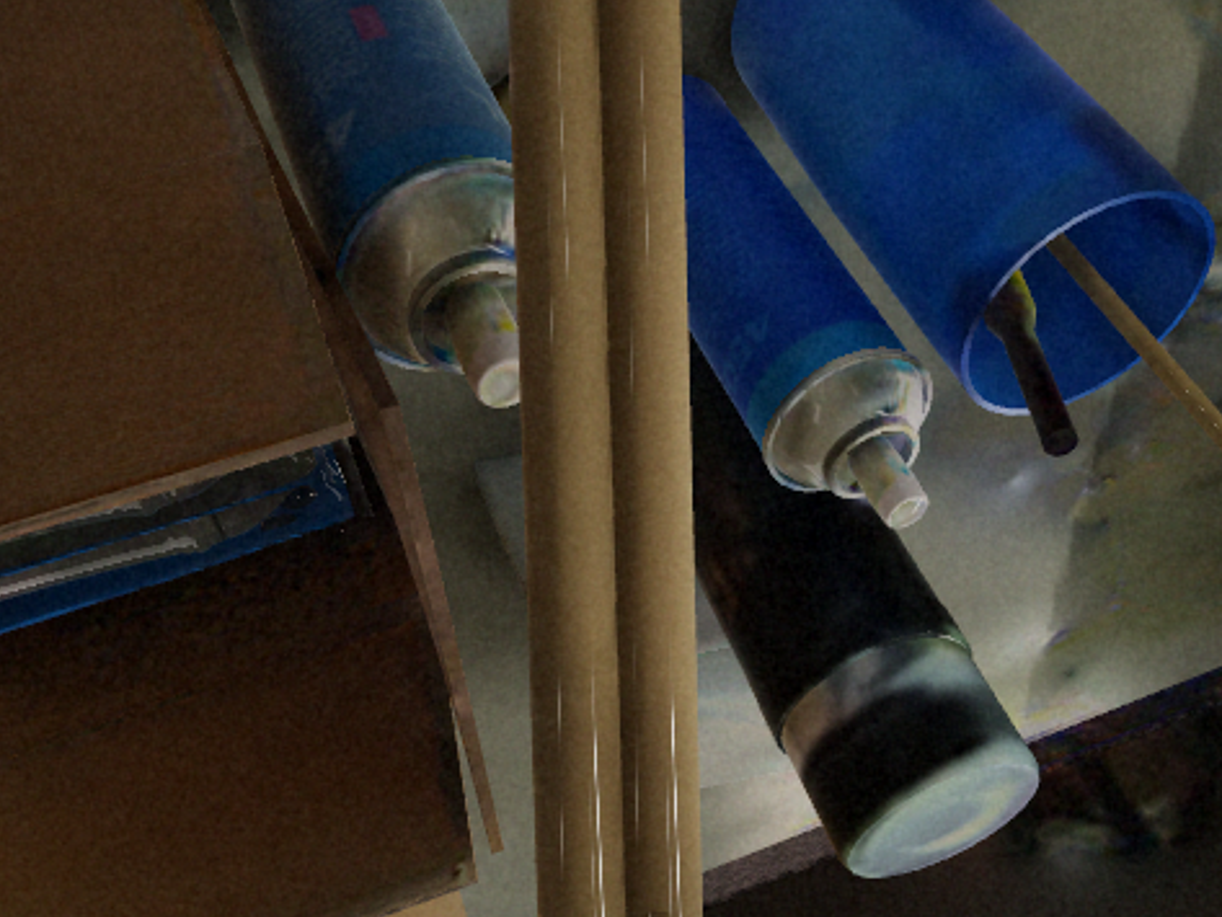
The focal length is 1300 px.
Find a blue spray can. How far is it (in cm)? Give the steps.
Position in the image: (833, 368)
Edge pixels: (710, 365), (844, 265)
Span in the image = sqrt((844 - 710)**2 + (365 - 265)**2) = 167 px
True span ~ 4.9 cm
Distance from the camera = focal length * true span / span in the image = 1300 * 4.9 / 167 = 38.1 cm
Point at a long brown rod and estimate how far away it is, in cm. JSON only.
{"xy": [665, 716], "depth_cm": 8.1}
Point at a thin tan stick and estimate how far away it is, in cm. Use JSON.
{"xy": [1215, 430], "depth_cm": 35.4}
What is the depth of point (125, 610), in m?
0.404
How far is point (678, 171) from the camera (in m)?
0.081
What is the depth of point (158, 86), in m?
0.275
